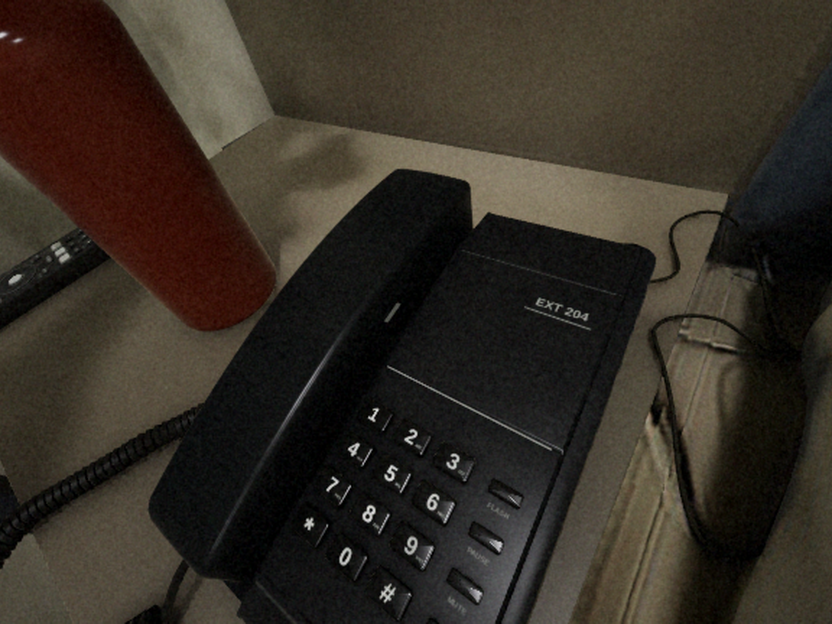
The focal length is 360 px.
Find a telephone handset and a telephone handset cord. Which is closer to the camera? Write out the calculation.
Telephone handset: at (364, 276), depth ≈ 14.6 cm
Telephone handset cord: at (3, 540), depth ≈ 17.1 cm
Depths: 14.6 < 17.1
Answer: telephone handset
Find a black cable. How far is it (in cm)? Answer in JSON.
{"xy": [656, 345], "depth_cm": 17.4}
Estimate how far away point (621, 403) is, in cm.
16.6
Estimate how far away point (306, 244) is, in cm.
28.0
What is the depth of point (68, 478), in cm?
18.1
